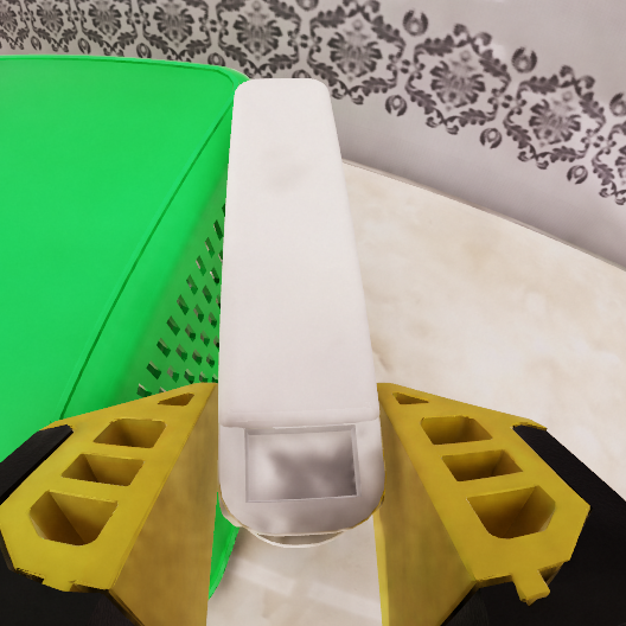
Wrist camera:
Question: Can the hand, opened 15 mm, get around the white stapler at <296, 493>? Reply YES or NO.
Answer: NO

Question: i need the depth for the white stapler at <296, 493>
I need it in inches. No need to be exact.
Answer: about 3 in

